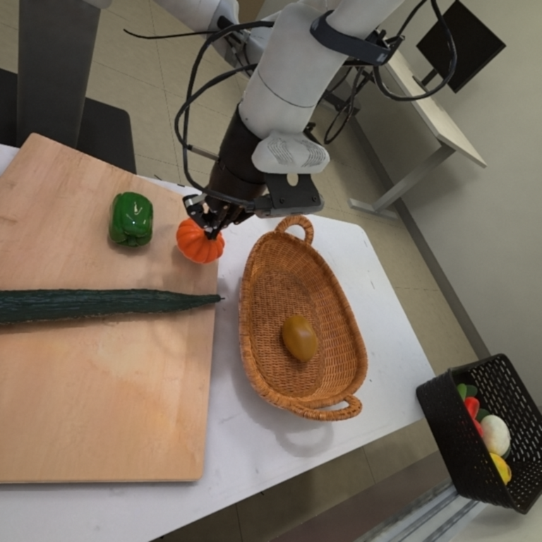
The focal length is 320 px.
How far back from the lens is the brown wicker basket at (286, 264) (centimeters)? 74.2 centimetres
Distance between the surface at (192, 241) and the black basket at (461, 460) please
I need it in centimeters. 72.8 centimetres
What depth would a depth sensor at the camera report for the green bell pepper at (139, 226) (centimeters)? 49.4 centimetres
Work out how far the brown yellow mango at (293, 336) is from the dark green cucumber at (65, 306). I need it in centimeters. 36.9 centimetres
